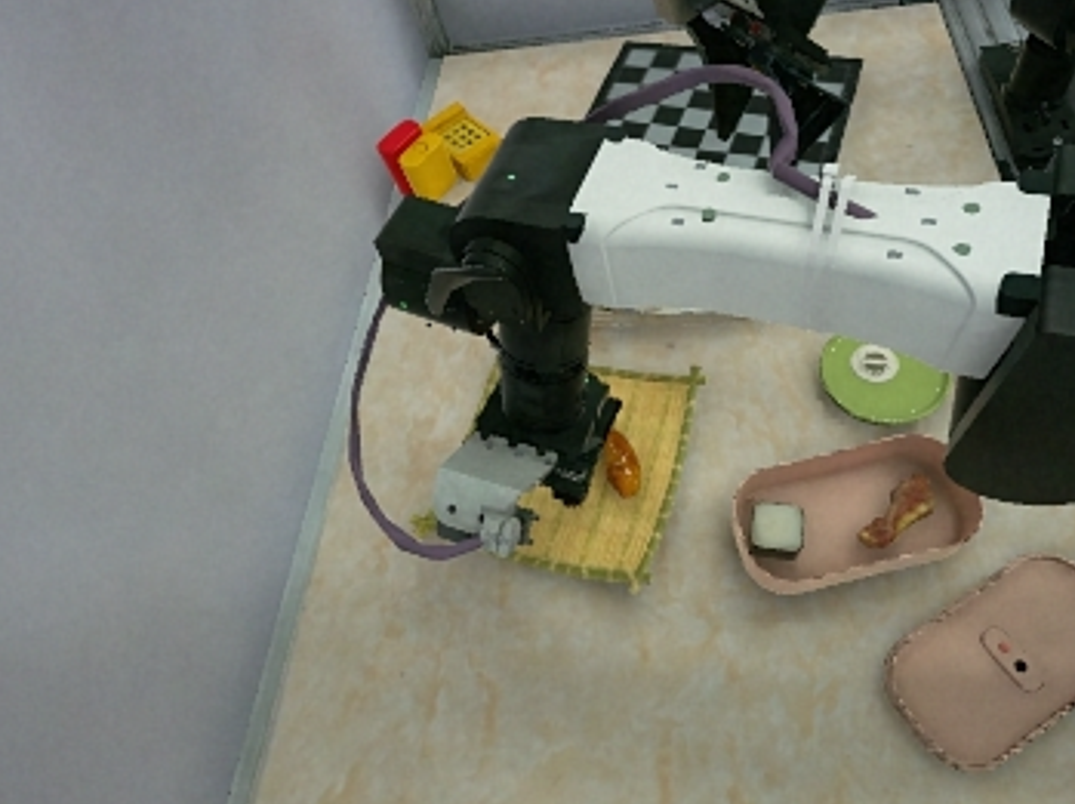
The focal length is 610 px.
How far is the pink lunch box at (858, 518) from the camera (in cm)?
51.1
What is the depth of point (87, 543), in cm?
40.0
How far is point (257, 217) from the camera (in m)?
0.57
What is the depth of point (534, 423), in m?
0.40
